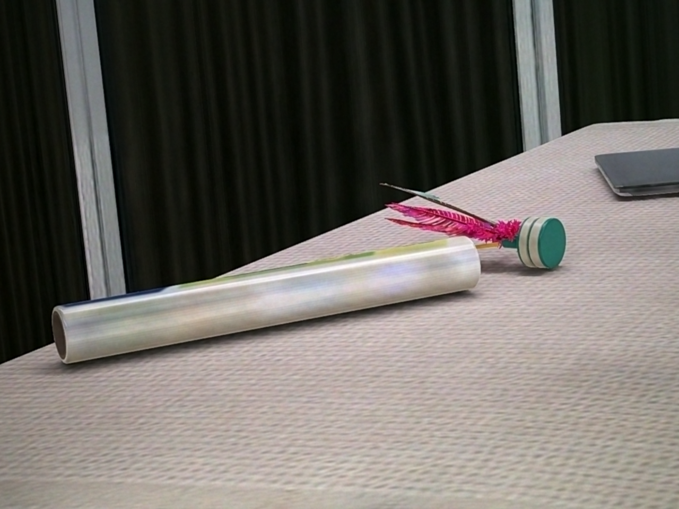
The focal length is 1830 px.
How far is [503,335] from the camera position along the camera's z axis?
3.809ft

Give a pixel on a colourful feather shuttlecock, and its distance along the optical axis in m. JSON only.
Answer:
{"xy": [537, 245], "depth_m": 1.329}

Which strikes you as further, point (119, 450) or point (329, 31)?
point (329, 31)

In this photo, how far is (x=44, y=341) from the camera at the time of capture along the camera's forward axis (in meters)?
2.021

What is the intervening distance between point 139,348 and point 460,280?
233mm

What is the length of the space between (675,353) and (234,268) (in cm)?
115.7

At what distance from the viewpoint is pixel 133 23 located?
211.1 centimetres

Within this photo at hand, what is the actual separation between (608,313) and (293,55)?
103.4 centimetres

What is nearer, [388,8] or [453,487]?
[453,487]

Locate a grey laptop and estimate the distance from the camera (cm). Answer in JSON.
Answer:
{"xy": [631, 175], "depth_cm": 165.6}

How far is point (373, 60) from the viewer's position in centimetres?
219.4

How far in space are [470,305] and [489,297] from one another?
0.081 ft

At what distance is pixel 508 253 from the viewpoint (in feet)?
4.676

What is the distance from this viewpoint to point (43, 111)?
6.662 ft

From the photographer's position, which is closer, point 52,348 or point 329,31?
point 52,348

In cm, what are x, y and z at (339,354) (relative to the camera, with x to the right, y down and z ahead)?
(0.0, 6.3, 115.2)

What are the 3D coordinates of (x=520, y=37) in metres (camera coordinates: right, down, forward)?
(0.221, -0.265, 2.229)

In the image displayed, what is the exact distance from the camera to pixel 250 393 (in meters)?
1.080

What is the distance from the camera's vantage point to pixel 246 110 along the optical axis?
216.1 centimetres
